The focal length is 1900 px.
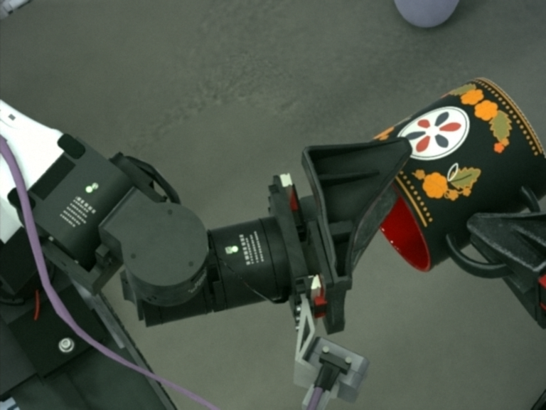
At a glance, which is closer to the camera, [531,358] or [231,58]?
[531,358]

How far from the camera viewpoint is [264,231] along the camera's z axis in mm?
1309

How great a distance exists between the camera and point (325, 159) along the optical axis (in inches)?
51.87

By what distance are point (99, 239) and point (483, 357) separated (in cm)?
52.5

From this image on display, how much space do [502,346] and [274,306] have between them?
212 mm

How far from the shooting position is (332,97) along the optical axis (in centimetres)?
182.1

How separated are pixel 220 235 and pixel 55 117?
55.9cm

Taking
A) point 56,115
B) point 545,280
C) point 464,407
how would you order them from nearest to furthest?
point 545,280
point 464,407
point 56,115

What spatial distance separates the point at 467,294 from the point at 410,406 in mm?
118

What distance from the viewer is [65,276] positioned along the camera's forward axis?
174.5 cm

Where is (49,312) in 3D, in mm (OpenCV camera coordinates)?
(-203, 98, 1732)

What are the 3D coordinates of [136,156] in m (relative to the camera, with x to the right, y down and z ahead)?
(-0.130, -0.046, 1.811)

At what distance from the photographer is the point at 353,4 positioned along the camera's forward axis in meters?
1.86

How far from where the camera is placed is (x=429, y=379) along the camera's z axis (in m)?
1.72

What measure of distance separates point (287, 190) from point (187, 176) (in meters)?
0.49

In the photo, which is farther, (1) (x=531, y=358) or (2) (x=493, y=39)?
(2) (x=493, y=39)

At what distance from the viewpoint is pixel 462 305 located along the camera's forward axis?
173.9cm

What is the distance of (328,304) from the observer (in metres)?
1.30

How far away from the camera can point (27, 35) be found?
1.86 meters

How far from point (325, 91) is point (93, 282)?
1.875 ft

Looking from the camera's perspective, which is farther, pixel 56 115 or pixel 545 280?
pixel 56 115

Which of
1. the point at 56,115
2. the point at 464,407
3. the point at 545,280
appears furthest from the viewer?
the point at 56,115

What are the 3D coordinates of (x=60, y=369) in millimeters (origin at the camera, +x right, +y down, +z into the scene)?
(-193, 148, 1722)
